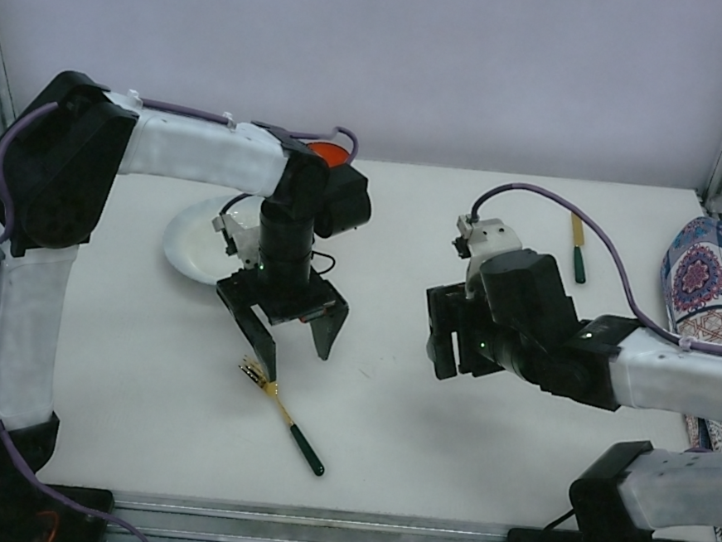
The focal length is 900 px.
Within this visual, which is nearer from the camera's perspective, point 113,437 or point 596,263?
point 113,437

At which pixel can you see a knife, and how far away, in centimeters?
(577, 270), 129.1 centimeters

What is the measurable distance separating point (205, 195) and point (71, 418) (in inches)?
18.61

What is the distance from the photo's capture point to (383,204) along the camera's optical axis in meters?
1.411

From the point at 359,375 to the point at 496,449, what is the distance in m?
0.195

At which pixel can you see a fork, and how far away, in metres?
(302,442), 1.010 metres

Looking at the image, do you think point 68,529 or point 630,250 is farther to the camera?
point 630,250

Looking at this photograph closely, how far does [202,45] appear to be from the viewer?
4.730 feet

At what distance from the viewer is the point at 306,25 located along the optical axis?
140.8 cm

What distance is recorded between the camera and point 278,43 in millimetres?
1430

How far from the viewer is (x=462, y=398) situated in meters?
1.095

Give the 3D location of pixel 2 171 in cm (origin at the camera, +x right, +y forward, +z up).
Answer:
(-27.5, 69.6, 7.6)

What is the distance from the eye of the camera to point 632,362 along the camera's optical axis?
73.5cm

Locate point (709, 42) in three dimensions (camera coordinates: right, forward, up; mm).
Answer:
(542, 1377, 354)

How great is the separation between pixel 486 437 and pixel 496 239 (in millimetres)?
266

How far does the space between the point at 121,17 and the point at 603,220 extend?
0.827 meters

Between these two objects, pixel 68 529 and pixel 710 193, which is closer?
pixel 68 529

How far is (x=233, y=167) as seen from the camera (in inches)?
32.64

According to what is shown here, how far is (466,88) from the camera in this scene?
1456 millimetres
